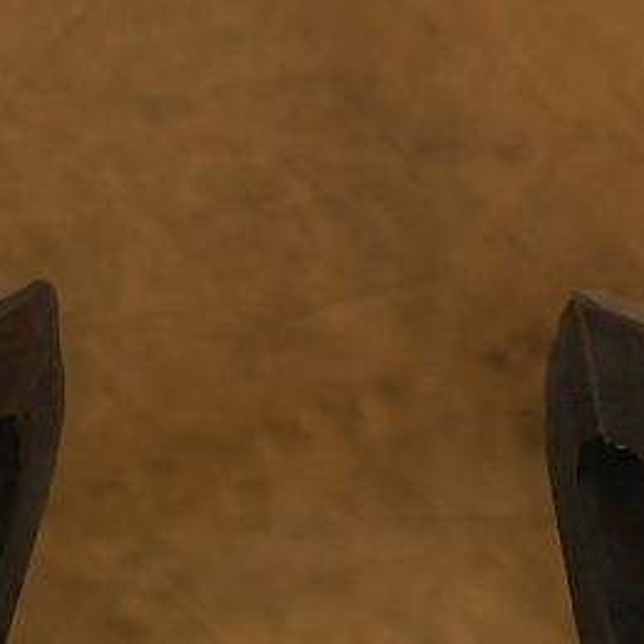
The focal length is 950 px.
Can you tell how far the surface at (573, 63) is from the camera?

Roughly 5 inches

What's the depth to the surface at (258, 395)?

Roughly 6 inches

How much extra distance from the camera does the surface at (122, 523) have compared with the surface at (610, 509)?

Roughly 2 inches

The surface at (573, 63) to the surface at (256, 241), how far?

Roughly 2 inches

What's the depth of the surface at (256, 241) in this frame?

Roughly 5 inches

Check: the surface at (127, 377) nearer than 4 inches to camera? Return a boolean.

False

